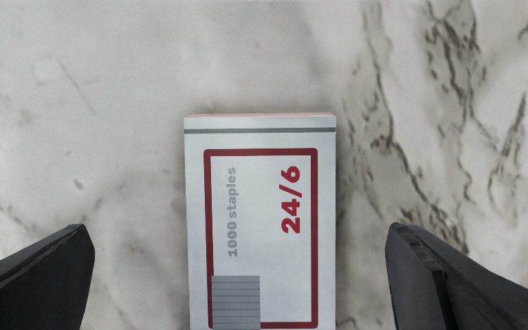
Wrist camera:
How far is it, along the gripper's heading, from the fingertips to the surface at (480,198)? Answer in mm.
16 millimeters
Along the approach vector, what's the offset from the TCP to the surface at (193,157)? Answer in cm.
1.4 centimeters
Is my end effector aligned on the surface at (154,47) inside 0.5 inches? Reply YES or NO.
NO
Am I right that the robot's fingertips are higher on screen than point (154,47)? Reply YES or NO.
NO
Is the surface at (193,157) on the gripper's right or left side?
Left
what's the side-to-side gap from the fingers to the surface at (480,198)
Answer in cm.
Right 6.2 centimeters
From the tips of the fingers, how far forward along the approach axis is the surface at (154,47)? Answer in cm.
4.3 centimeters
